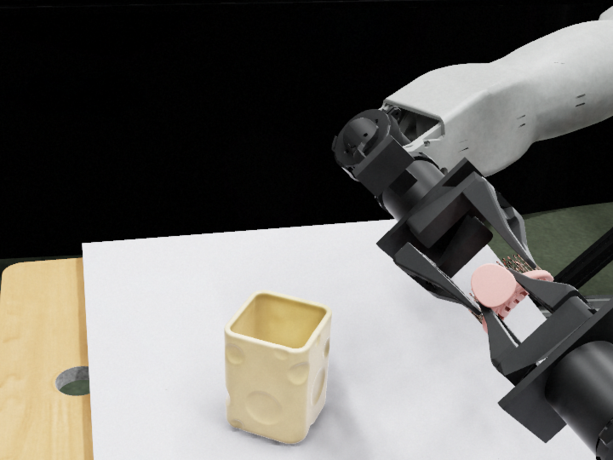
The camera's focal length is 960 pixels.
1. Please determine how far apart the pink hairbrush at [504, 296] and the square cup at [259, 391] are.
Around 0.26 metres, point to point.
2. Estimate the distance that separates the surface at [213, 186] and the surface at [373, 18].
Roughly 0.52 metres.
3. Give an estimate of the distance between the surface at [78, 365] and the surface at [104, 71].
About 1.12 metres apart.
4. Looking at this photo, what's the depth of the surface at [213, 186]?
Maybe 2.17 metres.
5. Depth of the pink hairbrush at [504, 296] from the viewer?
Close to 0.69 metres.
